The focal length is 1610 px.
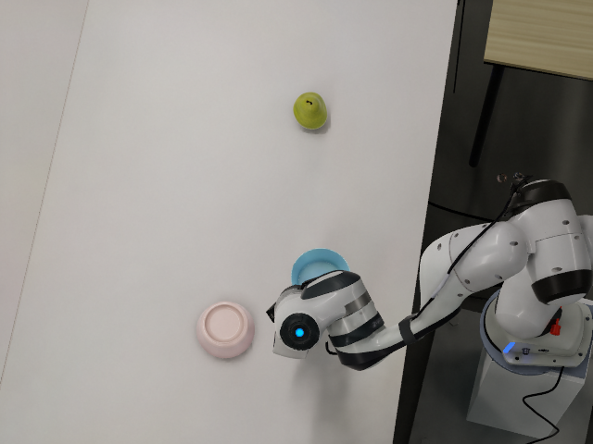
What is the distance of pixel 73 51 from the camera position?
3.498m

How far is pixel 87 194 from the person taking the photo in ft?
11.114

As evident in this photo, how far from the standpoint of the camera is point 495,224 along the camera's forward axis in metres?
2.716

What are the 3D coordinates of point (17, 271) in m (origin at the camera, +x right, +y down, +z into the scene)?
(-0.578, 0.103, 3.334)

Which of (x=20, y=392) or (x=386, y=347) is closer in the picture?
(x=386, y=347)

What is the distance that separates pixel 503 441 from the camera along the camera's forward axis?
3.958m

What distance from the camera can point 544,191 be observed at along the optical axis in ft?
8.986

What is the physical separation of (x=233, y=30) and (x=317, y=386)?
81.4 cm

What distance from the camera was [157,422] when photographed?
3228 millimetres

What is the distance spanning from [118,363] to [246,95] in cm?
64.4

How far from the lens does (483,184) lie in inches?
165.22

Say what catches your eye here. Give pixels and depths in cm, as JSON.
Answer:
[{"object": "green pear", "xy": [306, 113], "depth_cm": 336.8}, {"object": "pink bowl", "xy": [221, 326], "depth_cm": 324.3}]

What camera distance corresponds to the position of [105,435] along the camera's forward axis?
322.0 cm

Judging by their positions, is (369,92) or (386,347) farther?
(369,92)

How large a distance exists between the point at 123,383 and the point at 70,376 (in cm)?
10.9

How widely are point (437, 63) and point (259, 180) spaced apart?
0.468 m

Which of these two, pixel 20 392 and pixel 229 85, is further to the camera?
pixel 229 85

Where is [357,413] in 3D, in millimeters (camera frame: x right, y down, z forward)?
(122, 385, 3230)
